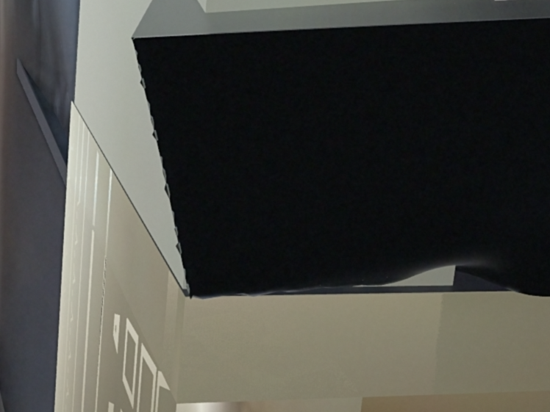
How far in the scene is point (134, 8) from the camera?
1.604 metres

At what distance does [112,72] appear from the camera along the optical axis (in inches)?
67.76

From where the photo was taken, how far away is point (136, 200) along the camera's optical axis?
5.221ft

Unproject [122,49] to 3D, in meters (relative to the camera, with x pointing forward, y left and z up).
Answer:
(1.667, 0.171, 0.175)

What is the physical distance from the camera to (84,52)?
1.910 m

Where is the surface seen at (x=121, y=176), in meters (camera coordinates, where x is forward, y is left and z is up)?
(1.670, 0.172, 0.033)

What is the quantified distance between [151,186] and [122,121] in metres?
0.172

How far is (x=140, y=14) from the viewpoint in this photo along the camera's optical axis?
1.574m

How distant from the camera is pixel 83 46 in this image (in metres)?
1.915

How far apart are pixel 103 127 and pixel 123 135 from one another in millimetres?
124

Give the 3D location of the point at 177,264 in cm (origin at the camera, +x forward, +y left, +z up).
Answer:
(140.8, 9.2, -5.5)

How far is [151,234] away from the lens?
59.86 inches

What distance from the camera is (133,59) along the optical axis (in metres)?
1.607

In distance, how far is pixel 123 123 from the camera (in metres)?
1.662

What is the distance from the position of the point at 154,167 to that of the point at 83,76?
17.52 inches
